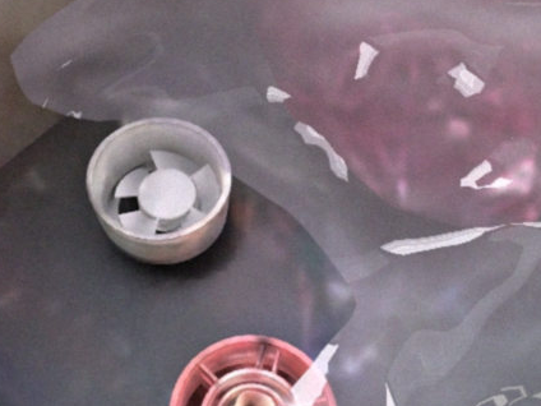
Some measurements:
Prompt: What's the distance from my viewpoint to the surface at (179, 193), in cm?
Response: Around 30.7 centimetres.

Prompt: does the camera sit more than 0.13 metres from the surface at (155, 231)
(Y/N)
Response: Y

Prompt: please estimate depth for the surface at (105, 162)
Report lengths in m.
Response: Close to 0.305 metres.

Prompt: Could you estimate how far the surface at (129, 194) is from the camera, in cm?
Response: Close to 30.6 centimetres.

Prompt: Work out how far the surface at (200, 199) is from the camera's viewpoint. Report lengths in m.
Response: About 0.313 metres.

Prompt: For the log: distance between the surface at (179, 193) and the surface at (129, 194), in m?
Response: ~0.020 metres

